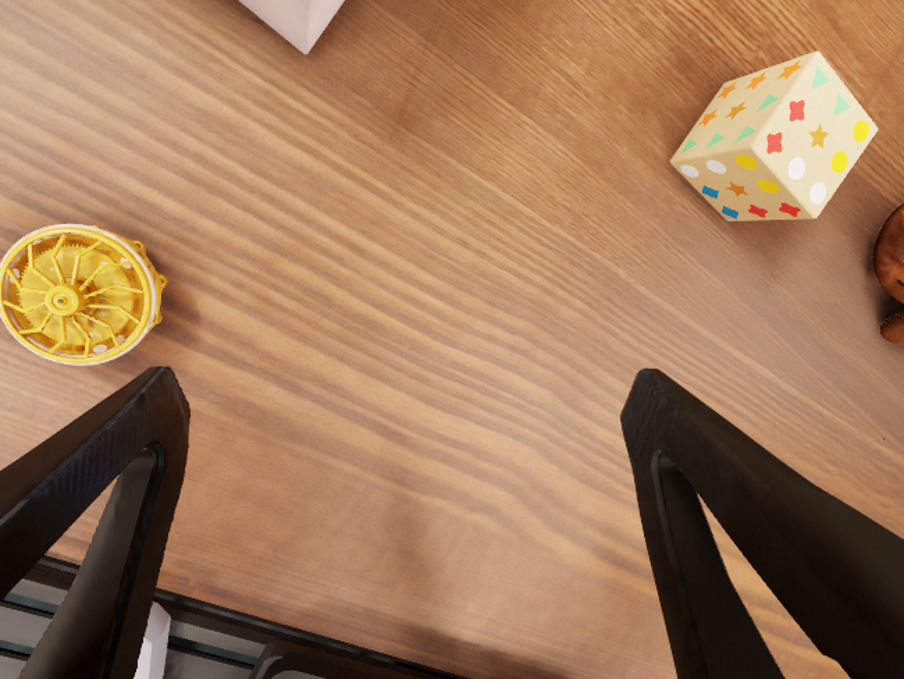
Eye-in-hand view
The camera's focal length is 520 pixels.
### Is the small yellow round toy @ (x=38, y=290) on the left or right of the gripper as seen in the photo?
left

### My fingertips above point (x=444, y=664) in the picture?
yes

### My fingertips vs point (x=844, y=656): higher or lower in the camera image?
higher

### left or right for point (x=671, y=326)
right

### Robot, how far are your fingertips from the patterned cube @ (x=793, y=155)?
approx. 21.6 cm

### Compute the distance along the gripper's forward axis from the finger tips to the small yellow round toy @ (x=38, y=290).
approx. 7.3 cm

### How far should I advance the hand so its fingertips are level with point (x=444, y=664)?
approx. 1.8 cm

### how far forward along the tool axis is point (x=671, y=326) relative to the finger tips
approx. 14.0 cm

